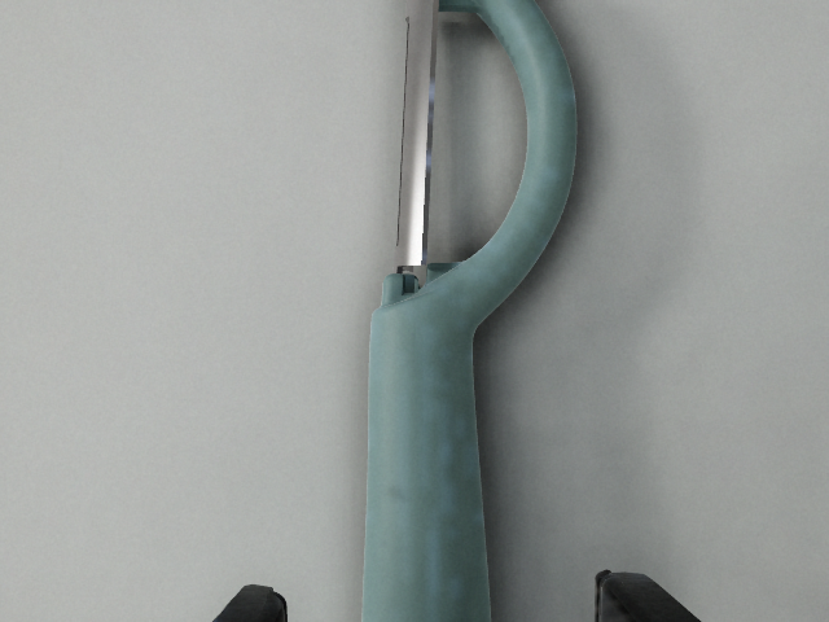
### Relative to my gripper, is pixel 60,26 on the left or the right? Tell me briefly.
It's left for pixel 60,26.

### Along the gripper's forward direction, how far do the fingertips have left to pixel 84,385? A rough figure will do. Tell me briefly.
It's 6 centimetres.

### Let me know the depth of the teal peeler at pixel 404,561. A rough figure will do. Tell me briefly.
About 15 centimetres from the camera.

### In the tool frame, what's the up-or-down component of the offset to pixel 84,385 from the tool axis? A rough figure will do. Tell me briefly.
Shift 2 centimetres up to line up.

### What side-to-side motion aligns the claw with pixel 87,544? A rough figure will do. Tell me briefly.
Probably 6 centimetres to the left.

